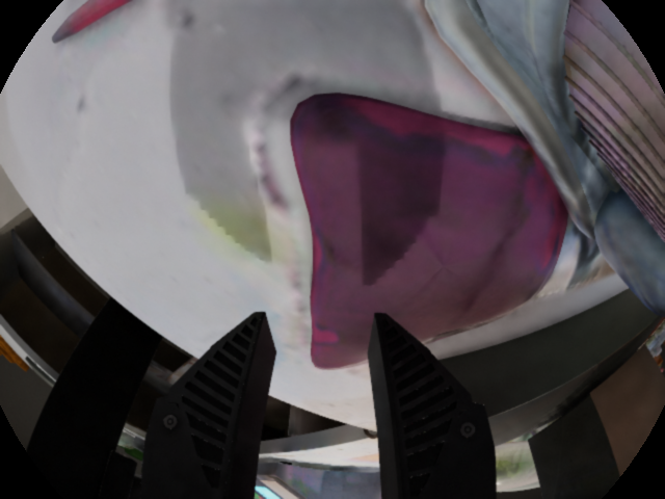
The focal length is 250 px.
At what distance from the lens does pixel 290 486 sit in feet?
1.210

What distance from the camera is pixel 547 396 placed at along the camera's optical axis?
118 millimetres

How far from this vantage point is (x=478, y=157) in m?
0.082

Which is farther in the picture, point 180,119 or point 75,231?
point 75,231

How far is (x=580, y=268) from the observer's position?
0.122m

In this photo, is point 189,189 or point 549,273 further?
point 549,273

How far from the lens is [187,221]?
0.103 m

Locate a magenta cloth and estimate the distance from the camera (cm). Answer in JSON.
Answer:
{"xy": [411, 241], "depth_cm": 10.0}

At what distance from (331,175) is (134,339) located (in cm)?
65.2

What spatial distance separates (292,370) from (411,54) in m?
0.197

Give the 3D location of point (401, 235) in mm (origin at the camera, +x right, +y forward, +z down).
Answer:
(28, 98, -6)

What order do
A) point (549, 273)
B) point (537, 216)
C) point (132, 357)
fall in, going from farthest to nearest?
point (132, 357)
point (549, 273)
point (537, 216)

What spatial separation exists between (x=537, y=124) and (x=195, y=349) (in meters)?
0.235

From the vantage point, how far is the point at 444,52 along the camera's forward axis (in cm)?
6.5

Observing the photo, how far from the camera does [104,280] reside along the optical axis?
0.126 m

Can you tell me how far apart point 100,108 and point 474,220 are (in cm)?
17.8

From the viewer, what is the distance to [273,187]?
96 millimetres

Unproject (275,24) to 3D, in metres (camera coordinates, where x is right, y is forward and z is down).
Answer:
(-0.019, 0.061, -0.077)
